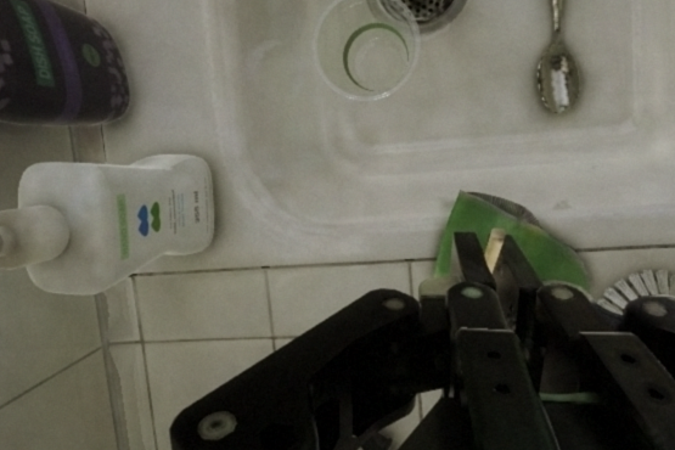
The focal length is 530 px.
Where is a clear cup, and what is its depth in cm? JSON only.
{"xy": [399, 51], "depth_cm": 56.3}
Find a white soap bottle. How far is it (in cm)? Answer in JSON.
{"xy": [121, 204], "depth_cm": 28.8}
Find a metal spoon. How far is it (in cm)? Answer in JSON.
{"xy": [553, 89], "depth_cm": 53.7}
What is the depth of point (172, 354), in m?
0.426
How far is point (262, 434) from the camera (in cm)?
8.0
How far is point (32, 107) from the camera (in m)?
0.310
